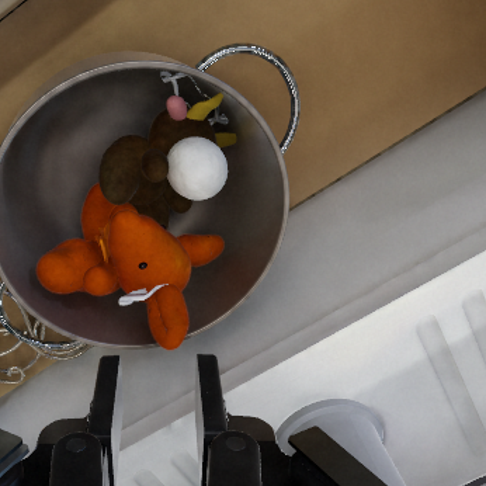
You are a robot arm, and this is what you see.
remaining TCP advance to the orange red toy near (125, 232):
7 cm.
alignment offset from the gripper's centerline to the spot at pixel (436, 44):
Right 13 cm and up 8 cm.
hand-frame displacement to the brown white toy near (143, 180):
Left 1 cm, up 4 cm and forward 9 cm.
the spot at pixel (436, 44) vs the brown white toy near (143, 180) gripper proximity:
The brown white toy near (143, 180).
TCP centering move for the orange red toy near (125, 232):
Left 1 cm and up 2 cm.
